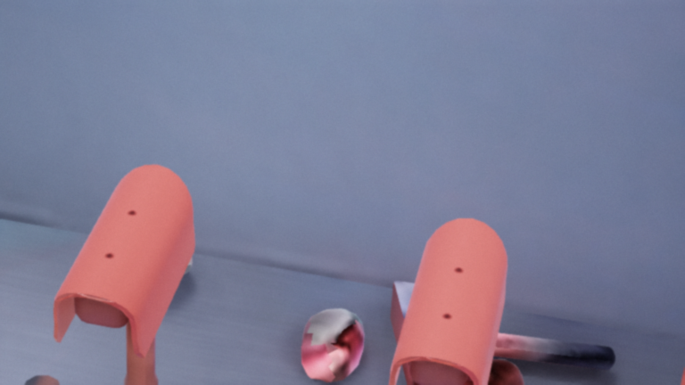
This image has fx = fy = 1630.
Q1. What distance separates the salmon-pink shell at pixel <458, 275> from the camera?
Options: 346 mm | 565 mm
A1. 565 mm

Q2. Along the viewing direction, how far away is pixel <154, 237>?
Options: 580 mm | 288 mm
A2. 580 mm

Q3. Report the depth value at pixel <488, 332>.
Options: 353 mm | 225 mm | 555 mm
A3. 555 mm

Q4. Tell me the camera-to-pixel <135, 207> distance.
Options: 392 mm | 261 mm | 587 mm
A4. 587 mm

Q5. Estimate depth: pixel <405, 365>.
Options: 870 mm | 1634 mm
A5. 870 mm

